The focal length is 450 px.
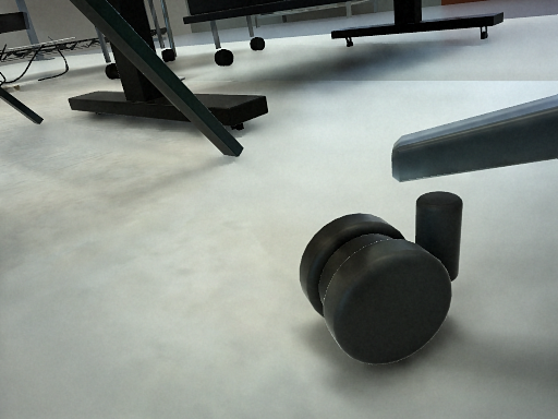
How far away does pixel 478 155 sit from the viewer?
0.190 m

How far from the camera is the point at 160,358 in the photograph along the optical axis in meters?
0.251

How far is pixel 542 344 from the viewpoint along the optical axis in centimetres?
22.3

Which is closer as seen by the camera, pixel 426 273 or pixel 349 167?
pixel 426 273

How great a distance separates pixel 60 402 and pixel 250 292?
0.403 ft

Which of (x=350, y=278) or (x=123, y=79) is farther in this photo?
(x=123, y=79)

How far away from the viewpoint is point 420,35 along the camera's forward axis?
1710 millimetres

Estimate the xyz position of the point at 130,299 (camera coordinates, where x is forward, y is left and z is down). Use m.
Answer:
(0.310, 0.103, 0.062)

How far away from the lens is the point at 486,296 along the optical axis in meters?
0.262

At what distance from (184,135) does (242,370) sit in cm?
55.4

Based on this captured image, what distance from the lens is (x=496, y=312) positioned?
9.79 inches

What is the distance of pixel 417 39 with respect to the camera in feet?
5.182

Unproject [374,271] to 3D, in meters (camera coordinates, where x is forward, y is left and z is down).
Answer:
(0.195, -0.041, 0.027)

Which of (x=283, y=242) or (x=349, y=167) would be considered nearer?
(x=283, y=242)

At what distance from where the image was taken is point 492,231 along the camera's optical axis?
32.8cm

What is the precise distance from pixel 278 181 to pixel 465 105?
1.172 feet

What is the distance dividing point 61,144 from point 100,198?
35.6 centimetres
